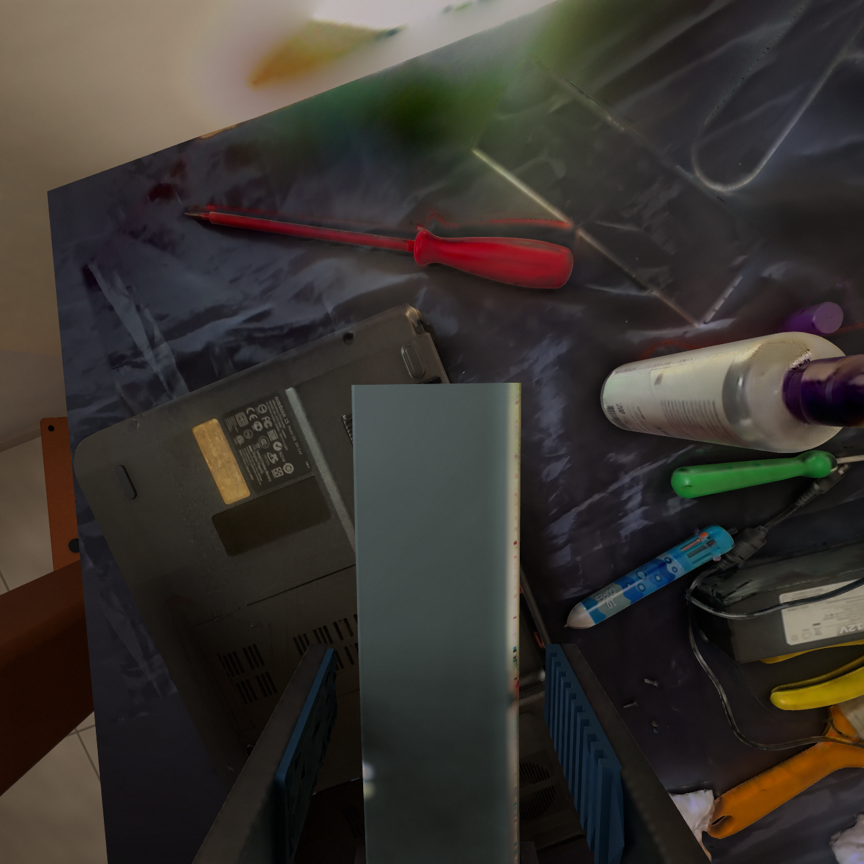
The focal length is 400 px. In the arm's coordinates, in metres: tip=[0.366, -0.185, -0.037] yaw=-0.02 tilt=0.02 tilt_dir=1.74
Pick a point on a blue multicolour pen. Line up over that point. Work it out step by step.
Blue multicolour pen: pixel (680, 555)
Going straight down, the gripper lands at: (441, 661)
Gap right in the image ~ 0.168 m
Gap up in the image ~ -0.022 m (measured parallel to the ground, though from here the point appears above the landing spot)
Image right, in the arm's axes = (cos(yaw), sin(yaw)) = (cos(-0.02), sin(-0.02)) = (1.000, -0.020)
Image up, in the arm's axes = (-sin(yaw), cos(yaw)) = (0.020, 1.000)
Move = gap right * image right + gap up * image up = 0.168 * (1.000, -0.020) + (-0.022) * (0.020, 1.000) = (0.168, -0.025) m
New position = tip + move = (0.366, -0.185) + (0.168, -0.025) = (0.534, -0.210) m
Length of the move = sqrt(0.168**2 + (-0.025)**2) = 0.170 m
Lined up already (within 0.02 m)? 0.170 >= 0.02, so no
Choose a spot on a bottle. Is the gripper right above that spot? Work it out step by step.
Bottle: pixel (759, 368)
Going straight down, the gripper lands at: (441, 661)
Gap right in the image ~ 0.119 m
Gap up in the image ~ 0.097 m
Image right, in the arm's axes = (cos(yaw), sin(yaw)) = (cos(-0.02), sin(-0.02)) = (1.000, -0.020)
Image up, in the arm's axes = (-sin(yaw), cos(yaw)) = (0.020, 1.000)
Move = gap right * image right + gap up * image up = 0.119 * (1.000, -0.020) + 0.097 * (0.020, 1.000) = (0.121, 0.095) m
New position = tip + move = (0.366, -0.185) + (0.121, 0.095) = (0.487, -0.090) m
Length of the move = sqrt(0.121**2 + 0.095**2) = 0.154 m
Lined up (within 0.02 m)? 0.154 >= 0.02, so no
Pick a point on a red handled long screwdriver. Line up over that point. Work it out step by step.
Red handled long screwdriver: pixel (526, 261)
Going straight down, the gripper lands at: (441, 661)
Gap right in the image ~ 0.056 m
Gap up in the image ~ 0.172 m
Image right, in the arm's axes = (cos(yaw), sin(yaw)) = (cos(-0.02), sin(-0.02)) = (1.000, -0.020)
Image up, in the arm's axes = (-sin(yaw), cos(yaw)) = (0.020, 1.000)
Move = gap right * image right + gap up * image up = 0.056 * (1.000, -0.020) + 0.172 * (0.020, 1.000) = (0.059, 0.171) m
New position = tip + move = (0.366, -0.185) + (0.059, 0.171) = (0.425, -0.014) m
Length of the move = sqrt(0.059**2 + 0.171**2) = 0.181 m
Lined up already (within 0.02 m)? 0.181 >= 0.02, so no
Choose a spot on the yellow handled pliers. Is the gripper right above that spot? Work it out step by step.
Yellow handled pliers: pixel (791, 700)
Going straight down, the gripper lands at: (441, 661)
Gap right in the image ~ 0.257 m
Gap up in the image ~ -0.131 m
Image right, in the arm's axes = (cos(yaw), sin(yaw)) = (cos(-0.02), sin(-0.02)) = (1.000, -0.020)
Image up, in the arm's axes = (-sin(yaw), cos(yaw)) = (0.020, 1.000)
Move = gap right * image right + gap up * image up = 0.257 * (1.000, -0.020) + (-0.131) * (0.020, 1.000) = (0.254, -0.136) m
New position = tip + move = (0.366, -0.185) + (0.254, -0.136) = (0.620, -0.321) m
Length of the move = sqrt(0.254**2 + (-0.136)**2) = 0.288 m
Lined up (within 0.02 m)? 0.288 >= 0.02, so no
